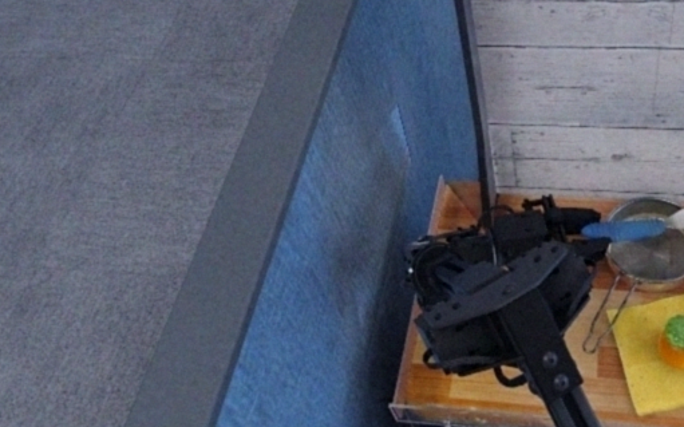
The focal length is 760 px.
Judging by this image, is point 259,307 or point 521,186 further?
point 521,186

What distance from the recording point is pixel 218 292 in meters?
0.56

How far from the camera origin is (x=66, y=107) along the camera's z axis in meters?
1.97

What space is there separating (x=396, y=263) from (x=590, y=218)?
0.28 meters

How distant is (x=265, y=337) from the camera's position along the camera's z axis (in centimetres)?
58.6

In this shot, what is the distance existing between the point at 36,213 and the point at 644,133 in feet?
4.75

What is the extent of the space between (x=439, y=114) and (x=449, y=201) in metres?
0.30

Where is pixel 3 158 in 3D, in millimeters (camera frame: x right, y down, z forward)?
(-775, -136, 1920)

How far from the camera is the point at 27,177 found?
6.115 feet

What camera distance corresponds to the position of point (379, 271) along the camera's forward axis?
33.70 inches

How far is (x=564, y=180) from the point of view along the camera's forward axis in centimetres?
78.4

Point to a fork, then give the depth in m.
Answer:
(609, 228), 0.707 m

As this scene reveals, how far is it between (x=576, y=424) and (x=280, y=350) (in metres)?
0.26

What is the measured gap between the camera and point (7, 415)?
1517 mm

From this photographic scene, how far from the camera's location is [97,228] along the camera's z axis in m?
1.72

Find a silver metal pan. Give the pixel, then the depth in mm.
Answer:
[657, 254], 740 mm

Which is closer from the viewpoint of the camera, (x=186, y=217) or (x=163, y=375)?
(x=163, y=375)

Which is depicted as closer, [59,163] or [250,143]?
[250,143]

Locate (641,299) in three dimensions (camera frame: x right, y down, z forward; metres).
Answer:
(0.295, 0.085, 0.721)
